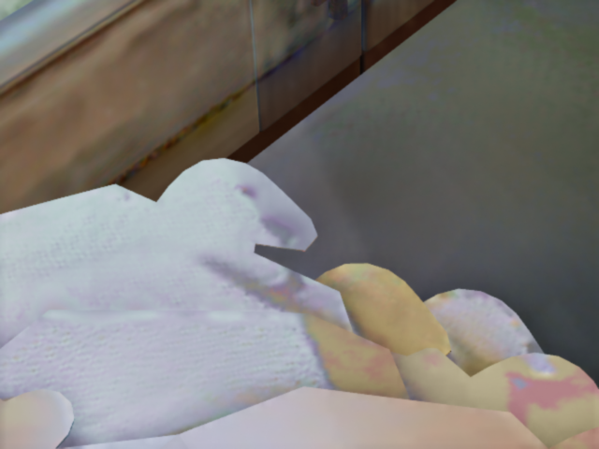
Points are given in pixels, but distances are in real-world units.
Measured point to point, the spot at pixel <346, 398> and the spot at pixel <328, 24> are 33.8 centimeters apart.
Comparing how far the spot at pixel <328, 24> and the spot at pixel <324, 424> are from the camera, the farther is the spot at pixel <328, 24>.
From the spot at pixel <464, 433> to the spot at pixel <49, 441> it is 8.9 centimeters.
